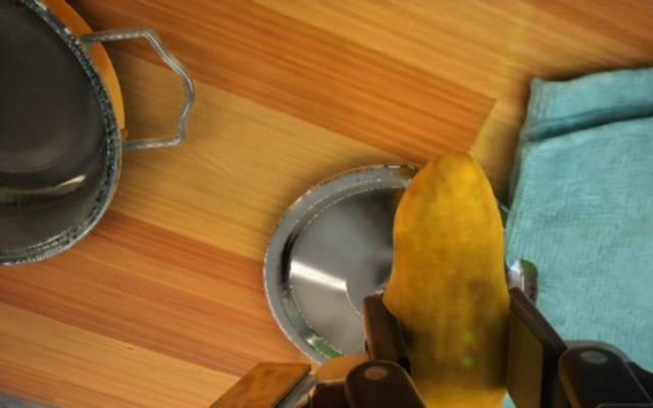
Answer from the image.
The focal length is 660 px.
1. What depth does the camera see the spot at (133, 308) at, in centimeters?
~26.2 centimeters.
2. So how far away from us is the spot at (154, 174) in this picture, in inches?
~9.1 inches.
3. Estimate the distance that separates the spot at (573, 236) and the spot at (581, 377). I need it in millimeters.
~113 millimeters.
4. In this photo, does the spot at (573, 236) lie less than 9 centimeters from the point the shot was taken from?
No.
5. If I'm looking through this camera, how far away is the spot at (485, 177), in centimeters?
~12.7 centimeters.
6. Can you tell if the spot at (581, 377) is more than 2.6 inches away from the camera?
Yes.
